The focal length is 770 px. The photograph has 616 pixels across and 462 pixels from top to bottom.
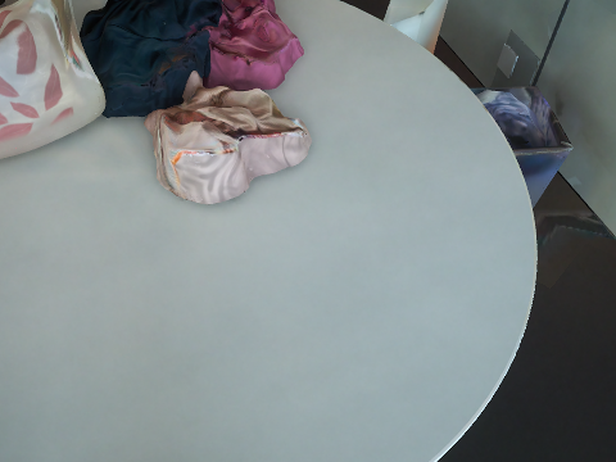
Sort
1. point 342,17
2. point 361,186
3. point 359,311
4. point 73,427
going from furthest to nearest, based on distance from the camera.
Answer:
point 342,17
point 361,186
point 359,311
point 73,427

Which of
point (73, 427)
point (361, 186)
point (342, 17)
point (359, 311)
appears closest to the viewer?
point (73, 427)

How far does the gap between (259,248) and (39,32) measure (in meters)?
0.38

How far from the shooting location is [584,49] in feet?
6.41

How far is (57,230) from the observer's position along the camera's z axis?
95.5 centimetres

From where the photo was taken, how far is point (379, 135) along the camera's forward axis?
3.664 ft

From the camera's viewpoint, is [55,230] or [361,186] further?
[361,186]

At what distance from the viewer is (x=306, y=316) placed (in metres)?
0.91

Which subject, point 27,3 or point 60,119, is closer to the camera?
point 27,3

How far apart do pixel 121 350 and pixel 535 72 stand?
1648mm

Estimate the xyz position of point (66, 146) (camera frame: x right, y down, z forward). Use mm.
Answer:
(-325, -113, 1045)

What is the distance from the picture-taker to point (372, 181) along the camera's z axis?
41.61 inches

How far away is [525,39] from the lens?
2.15 meters

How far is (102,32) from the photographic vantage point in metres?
1.15

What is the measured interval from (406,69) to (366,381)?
22.11 inches

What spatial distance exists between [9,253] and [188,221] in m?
0.21

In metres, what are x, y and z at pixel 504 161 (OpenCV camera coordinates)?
(0.284, -0.101, 1.107)

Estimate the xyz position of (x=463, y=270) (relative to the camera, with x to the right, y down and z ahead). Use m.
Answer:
(0.197, 0.049, 0.973)

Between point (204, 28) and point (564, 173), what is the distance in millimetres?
1350

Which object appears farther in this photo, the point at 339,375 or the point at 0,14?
the point at 0,14

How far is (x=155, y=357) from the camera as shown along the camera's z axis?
0.86 m

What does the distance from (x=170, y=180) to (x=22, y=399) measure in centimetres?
33.1

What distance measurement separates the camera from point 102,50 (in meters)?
1.12
